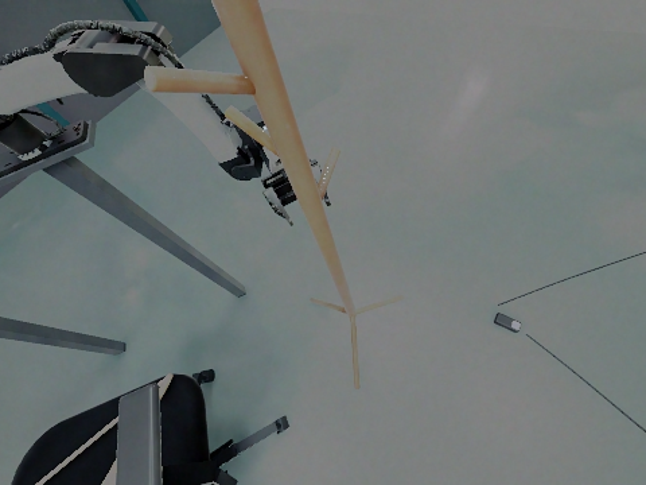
the brown wooden coat stand at 275,108 / the black office chair at 155,454 distance: 0.559 m
distant one of the brown wooden coat stand at 275,108, the black office chair at 155,454: the black office chair
depth at point 69,474: 0.682 m
farther object (point 432,272 | point 561,140): point 561,140
point 141,241 distance from lens: 1.645 m
lens-to-point 504,330 distance: 1.015 m
